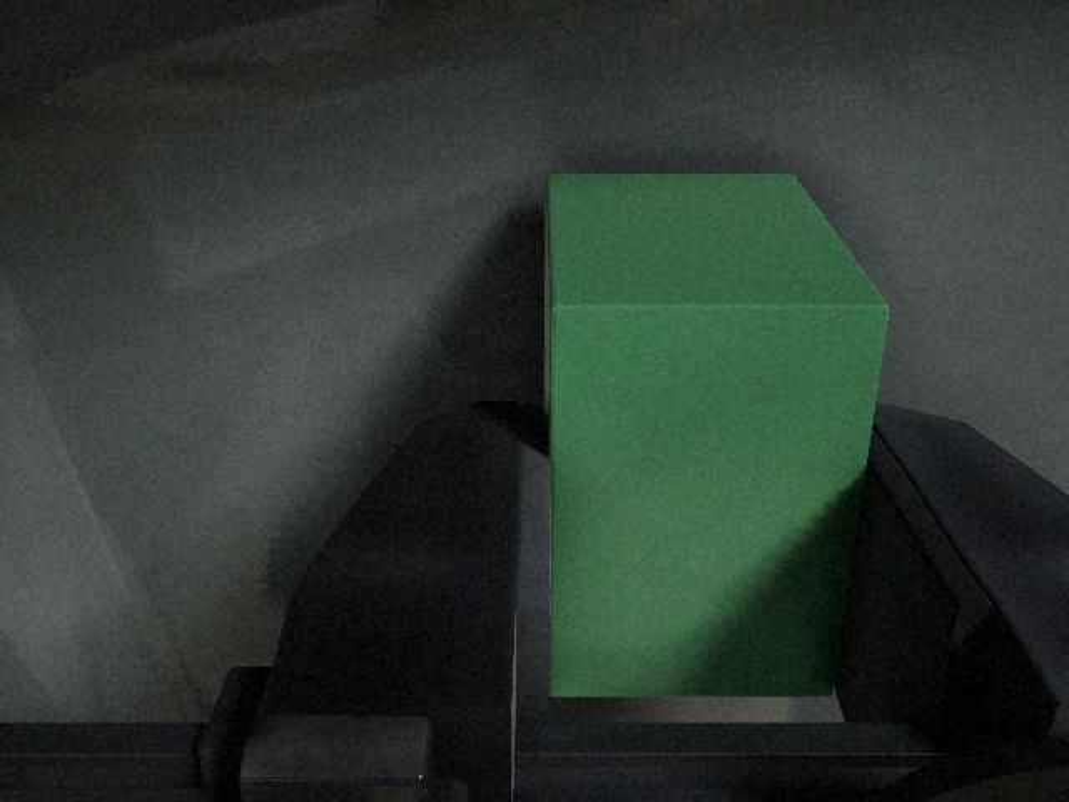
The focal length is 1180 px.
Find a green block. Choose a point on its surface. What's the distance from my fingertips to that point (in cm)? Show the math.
Where the fingertips would meet: pixel (682, 500), depth ~ 11.3 cm
Green block: pixel (667, 527), depth ~ 9.8 cm
Forward = object depth - fingertip depth = 9.8 - 11.3 = -1.5 cm
Right of the fingertips ~ -0.3 cm
Down from the fingertips ~ 0.1 cm
Distance = sqrt(forward**2 + right**2 + down**2) = sqrt((-1.5)**2 + (-0.3)**2 + 0.1**2) = 1.5 cm
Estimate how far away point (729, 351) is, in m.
0.091
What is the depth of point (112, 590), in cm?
14.9
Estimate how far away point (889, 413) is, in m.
0.106
